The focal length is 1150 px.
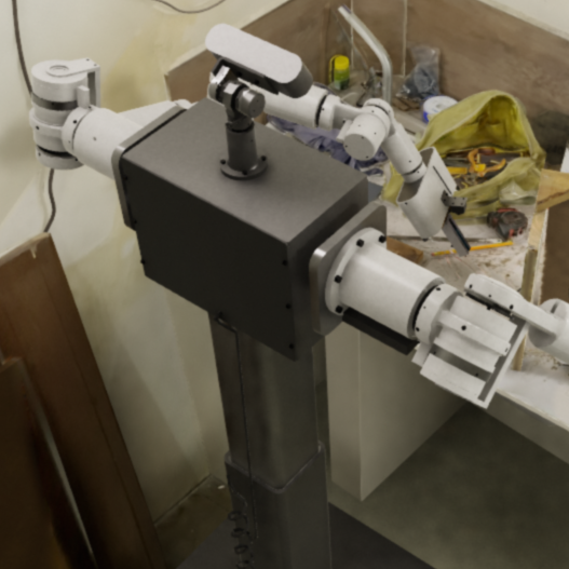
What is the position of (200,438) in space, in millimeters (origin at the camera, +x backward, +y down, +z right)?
(-3014, 404, -219)

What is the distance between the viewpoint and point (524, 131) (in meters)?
2.33

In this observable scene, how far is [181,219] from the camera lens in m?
1.65

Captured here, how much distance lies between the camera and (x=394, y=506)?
3.03 metres

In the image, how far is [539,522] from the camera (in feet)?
9.72

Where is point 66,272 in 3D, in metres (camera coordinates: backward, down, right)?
(-2.357, -0.020, -0.432)

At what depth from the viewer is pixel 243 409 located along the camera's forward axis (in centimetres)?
188.6

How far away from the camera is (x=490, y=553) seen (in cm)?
290.2

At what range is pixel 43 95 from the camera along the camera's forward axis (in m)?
1.83

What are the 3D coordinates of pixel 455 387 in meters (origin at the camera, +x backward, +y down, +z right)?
(-1.471, 0.132, 0.220)

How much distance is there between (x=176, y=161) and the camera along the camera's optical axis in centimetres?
165.1

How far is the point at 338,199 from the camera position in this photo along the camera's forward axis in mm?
1576
